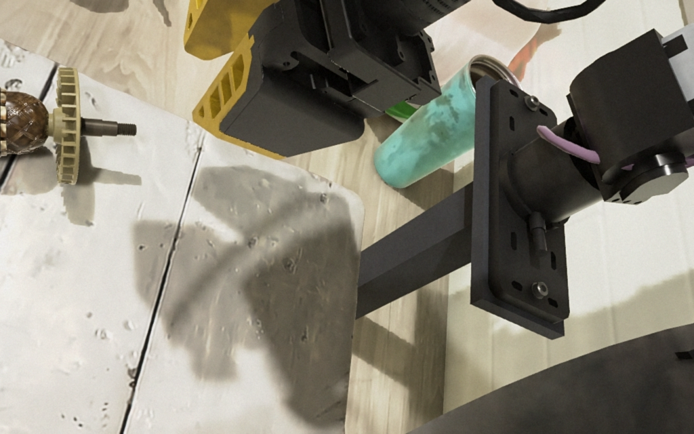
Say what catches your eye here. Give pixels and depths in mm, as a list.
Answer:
- dark brown motor armature (18, 129): 283 mm

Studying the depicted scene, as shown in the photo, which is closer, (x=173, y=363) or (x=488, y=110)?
(x=173, y=363)

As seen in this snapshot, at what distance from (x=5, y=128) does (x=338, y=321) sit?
0.660 ft

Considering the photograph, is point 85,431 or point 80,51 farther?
point 80,51

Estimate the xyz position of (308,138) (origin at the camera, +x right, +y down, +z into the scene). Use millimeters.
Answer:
(-16, -31, 257)

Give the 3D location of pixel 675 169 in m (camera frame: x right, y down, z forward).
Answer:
(0.193, -0.028, 0.378)

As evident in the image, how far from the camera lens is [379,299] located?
645 millimetres

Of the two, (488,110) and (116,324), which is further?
(488,110)

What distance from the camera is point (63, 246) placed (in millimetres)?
309

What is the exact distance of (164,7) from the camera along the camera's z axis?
786 millimetres

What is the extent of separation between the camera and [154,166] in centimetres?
35.3

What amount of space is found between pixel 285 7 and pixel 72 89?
128 millimetres

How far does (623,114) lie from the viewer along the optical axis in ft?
1.253

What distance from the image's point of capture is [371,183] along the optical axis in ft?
2.824

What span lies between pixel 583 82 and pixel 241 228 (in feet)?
0.758

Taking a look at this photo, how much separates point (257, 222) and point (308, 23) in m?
0.177

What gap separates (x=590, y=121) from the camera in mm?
402

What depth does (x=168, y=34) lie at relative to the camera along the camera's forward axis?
2.534ft
